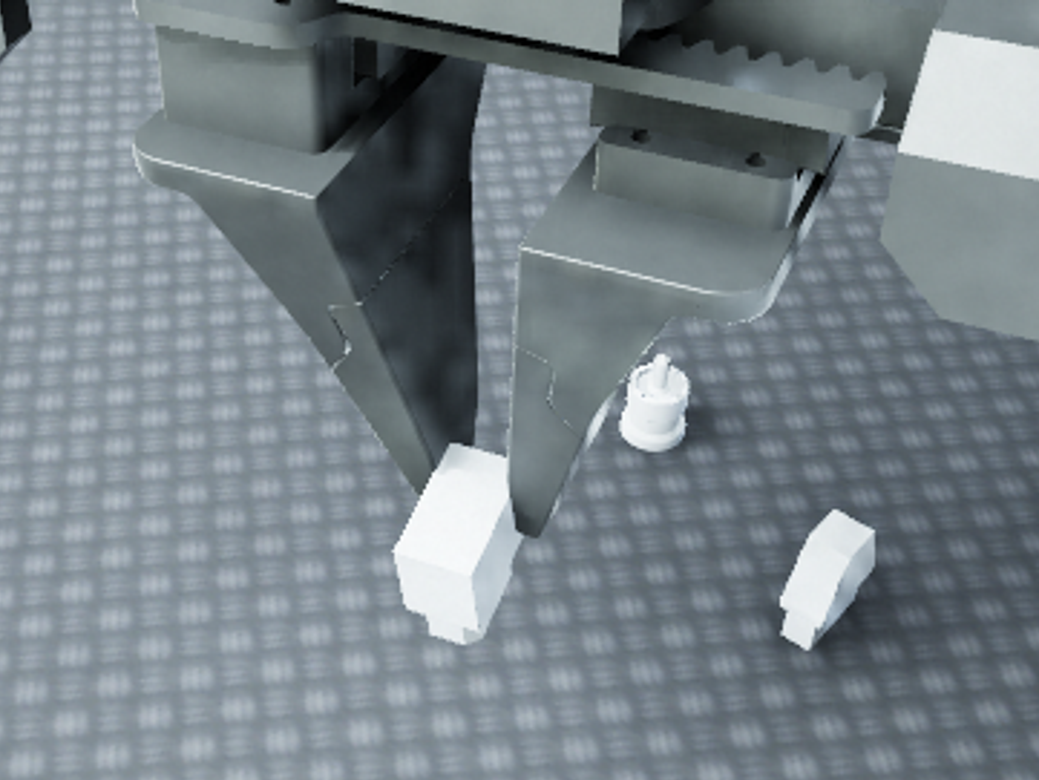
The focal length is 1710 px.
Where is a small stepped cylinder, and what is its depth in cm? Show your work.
Pixel: (651, 427)
Edge pixels: (627, 399), (684, 406)
Span in pixels = sqrt((684 - 627)^2 + (406 - 399)^2) = 57 px
Actual span: about 1.3 cm
Distance = focal length * actual span / span in pixels = 1710 * 1.3 / 57 = 39.0 cm
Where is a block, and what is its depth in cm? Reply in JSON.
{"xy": [470, 559], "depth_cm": 24.7}
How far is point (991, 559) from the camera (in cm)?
37.0
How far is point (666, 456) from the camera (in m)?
0.391
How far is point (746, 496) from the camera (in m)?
0.383
